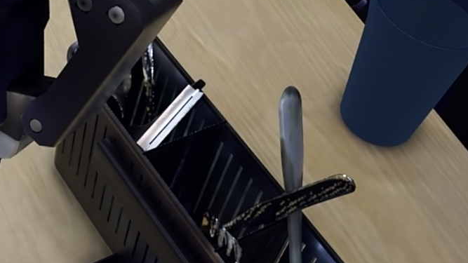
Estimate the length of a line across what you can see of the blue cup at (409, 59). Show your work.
True size: about 7.5 cm
Endpoints: (365, 23), (447, 90)
Size in the image = sqrt((447 - 365)^2 + (90 - 23)^2) = 106 px
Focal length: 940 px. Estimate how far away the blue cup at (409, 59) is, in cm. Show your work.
Distance = focal length * true size / size in the image = 940 * 7.5 / 106 = 66.5 cm
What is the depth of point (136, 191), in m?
0.54
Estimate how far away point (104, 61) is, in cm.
25.7
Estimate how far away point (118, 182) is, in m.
0.55
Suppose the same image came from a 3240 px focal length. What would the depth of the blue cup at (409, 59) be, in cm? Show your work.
Distance = focal length * true size / size in the image = 3240 * 7.5 / 106 = 229.2 cm
